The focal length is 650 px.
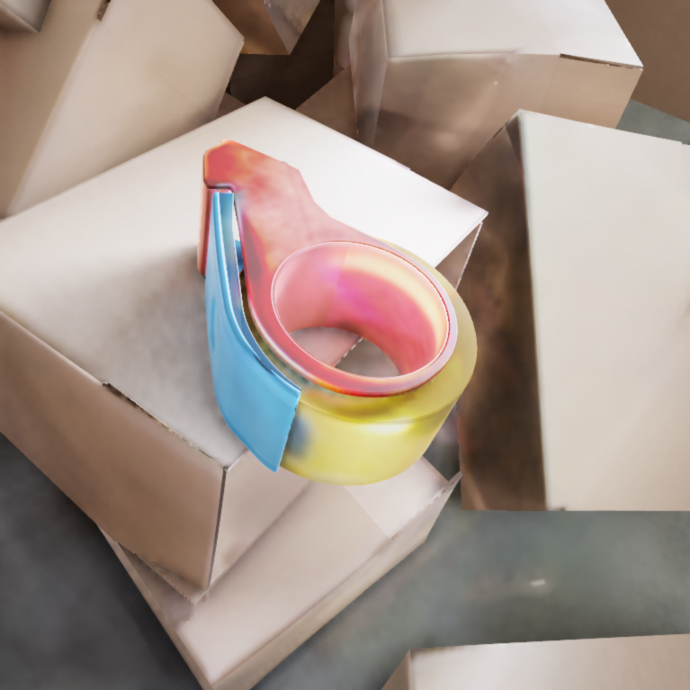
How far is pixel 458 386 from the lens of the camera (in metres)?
0.256

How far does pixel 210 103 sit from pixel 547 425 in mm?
326

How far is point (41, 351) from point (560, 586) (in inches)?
15.94

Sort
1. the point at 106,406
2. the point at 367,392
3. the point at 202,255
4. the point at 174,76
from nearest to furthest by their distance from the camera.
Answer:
the point at 367,392
the point at 106,406
the point at 202,255
the point at 174,76

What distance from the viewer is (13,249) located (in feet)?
1.066

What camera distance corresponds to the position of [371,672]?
44.8 centimetres

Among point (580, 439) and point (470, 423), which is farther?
point (470, 423)

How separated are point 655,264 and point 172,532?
347mm

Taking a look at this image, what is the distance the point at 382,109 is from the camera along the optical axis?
1.585 feet

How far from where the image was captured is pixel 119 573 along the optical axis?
0.475 meters

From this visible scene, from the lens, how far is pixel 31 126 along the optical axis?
372 mm

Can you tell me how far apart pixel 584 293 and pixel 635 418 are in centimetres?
8.5

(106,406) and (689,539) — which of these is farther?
(689,539)

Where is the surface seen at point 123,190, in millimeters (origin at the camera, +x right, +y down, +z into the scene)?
(-127, -88, 370)

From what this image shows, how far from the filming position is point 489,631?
0.471m

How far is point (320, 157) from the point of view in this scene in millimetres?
425

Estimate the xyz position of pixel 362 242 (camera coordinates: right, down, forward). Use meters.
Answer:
(0.008, -0.045, 0.286)

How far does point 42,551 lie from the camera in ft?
1.577

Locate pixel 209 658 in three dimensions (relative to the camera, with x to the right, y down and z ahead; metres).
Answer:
(-0.071, 0.163, 0.337)

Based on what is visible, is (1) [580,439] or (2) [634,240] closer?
(1) [580,439]

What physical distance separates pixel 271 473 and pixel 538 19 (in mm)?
389

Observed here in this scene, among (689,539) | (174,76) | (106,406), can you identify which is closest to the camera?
(106,406)

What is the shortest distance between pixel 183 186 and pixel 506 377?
24.2cm
